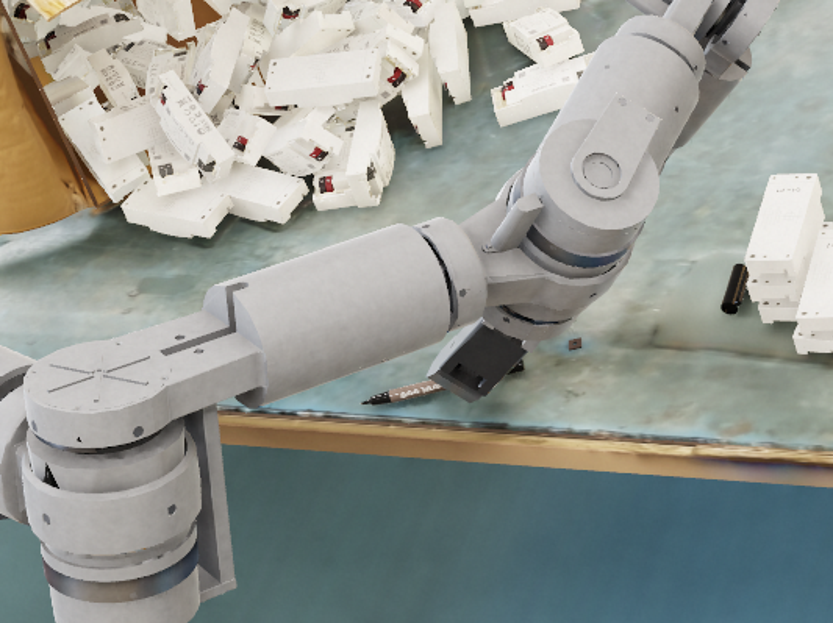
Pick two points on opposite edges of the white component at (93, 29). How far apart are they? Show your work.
Physical size ~ 9.2 cm
Opposite edges: (39, 54), (136, 11)
Apparent size = sqrt((136 - 39)**2 + (54 - 11)**2) = 106 px
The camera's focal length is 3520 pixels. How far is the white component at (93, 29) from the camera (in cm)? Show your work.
Distance = focal length * physical size / apparent size = 3520 * 9.2 / 106 = 305.5 cm
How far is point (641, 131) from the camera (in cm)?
205.2
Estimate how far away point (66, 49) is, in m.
3.04
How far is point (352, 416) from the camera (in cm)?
266.6
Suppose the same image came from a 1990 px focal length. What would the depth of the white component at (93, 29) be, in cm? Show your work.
Distance = focal length * physical size / apparent size = 1990 * 9.2 / 106 = 172.7 cm
